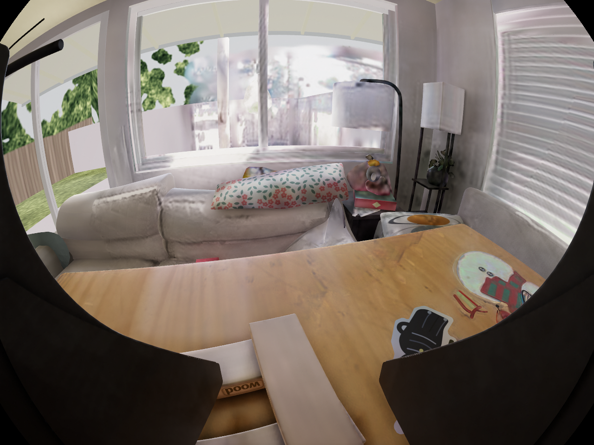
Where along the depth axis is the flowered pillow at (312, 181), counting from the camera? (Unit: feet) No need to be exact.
Around 4 feet.
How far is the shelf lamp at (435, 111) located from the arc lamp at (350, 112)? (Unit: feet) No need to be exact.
Around 2 feet.
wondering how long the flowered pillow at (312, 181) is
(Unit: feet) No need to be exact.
Around 2 feet.
